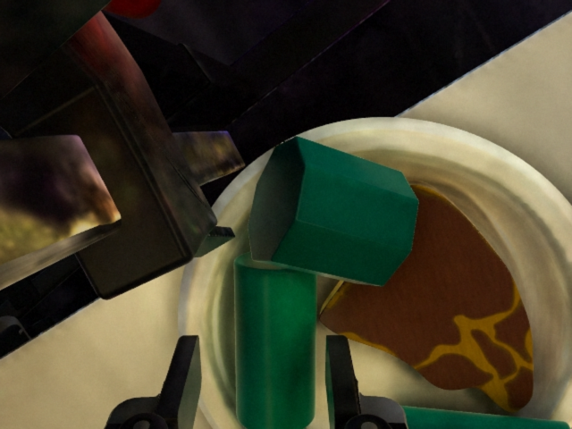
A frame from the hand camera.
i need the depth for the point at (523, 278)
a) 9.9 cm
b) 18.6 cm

b) 18.6 cm

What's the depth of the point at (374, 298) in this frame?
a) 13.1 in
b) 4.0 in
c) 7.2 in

c) 7.2 in

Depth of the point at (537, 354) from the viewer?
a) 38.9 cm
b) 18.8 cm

b) 18.8 cm

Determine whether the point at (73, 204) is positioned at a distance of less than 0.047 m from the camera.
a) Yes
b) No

b) No

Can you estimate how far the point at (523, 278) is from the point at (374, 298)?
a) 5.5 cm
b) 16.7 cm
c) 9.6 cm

a) 5.5 cm

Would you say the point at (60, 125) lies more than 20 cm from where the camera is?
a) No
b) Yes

a) No

